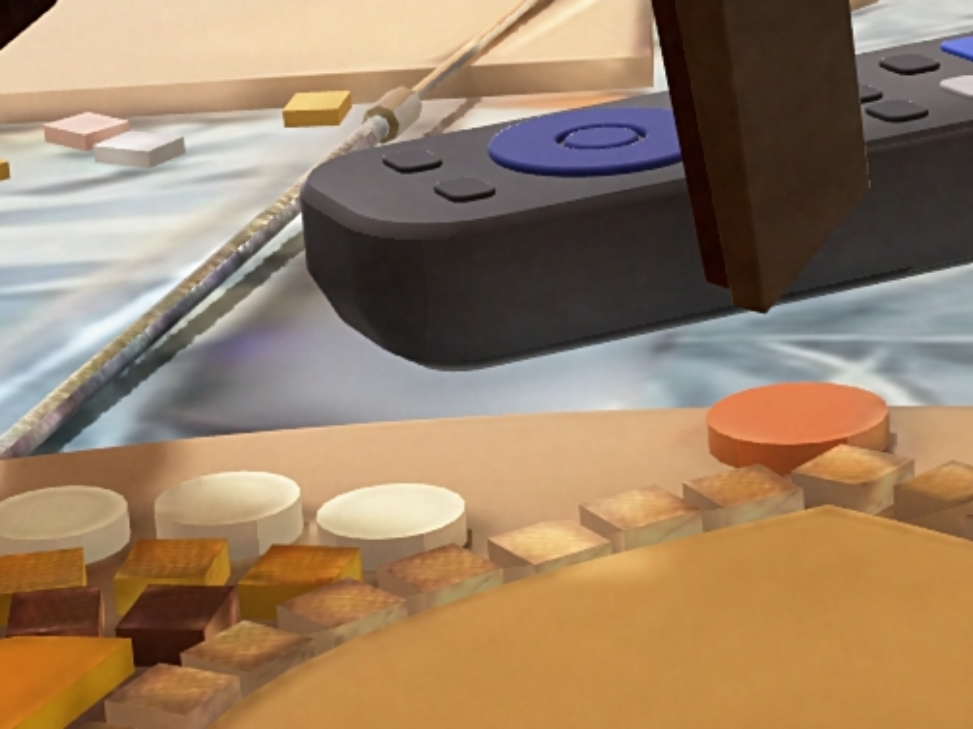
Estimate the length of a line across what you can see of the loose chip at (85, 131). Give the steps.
Actual span ≈ 1.3 cm
Edge pixels: (46, 141), (127, 121)
Span in pixels = √((127 - 46)² + (141 - 121)²) = 83 px
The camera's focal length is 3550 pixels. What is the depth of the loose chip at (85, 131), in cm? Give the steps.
Depth = focal length × actual span / span in pixels = 3550 × 1.3 / 83 = 55.6 cm
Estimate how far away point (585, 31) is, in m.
0.57
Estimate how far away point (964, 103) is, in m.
0.45
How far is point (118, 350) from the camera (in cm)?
43.6
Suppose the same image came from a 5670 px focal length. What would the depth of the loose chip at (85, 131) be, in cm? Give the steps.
Depth = focal length × actual span / span in pixels = 5670 × 1.3 / 83 = 88.8 cm
